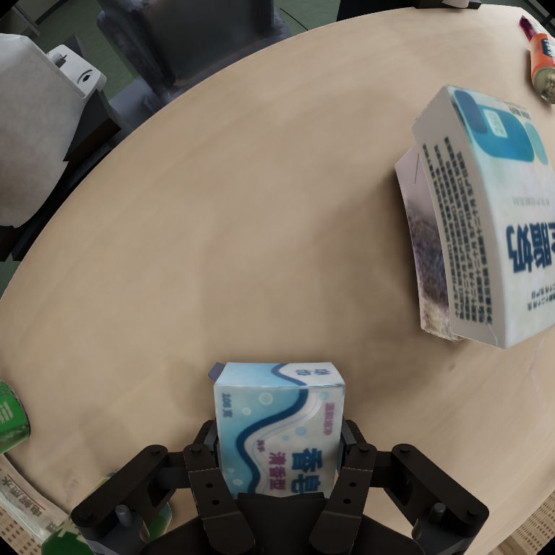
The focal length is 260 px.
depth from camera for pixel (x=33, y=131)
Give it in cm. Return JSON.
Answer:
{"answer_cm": 9.8}
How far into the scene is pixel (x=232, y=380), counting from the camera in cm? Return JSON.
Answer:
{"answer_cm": 11.5}
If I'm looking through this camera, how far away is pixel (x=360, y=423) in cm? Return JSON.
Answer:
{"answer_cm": 14.3}
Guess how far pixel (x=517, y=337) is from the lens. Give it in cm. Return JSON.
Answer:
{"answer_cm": 6.6}
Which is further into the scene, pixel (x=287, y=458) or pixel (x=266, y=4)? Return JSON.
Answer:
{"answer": "pixel (x=266, y=4)"}
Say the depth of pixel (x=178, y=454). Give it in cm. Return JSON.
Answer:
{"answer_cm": 9.6}
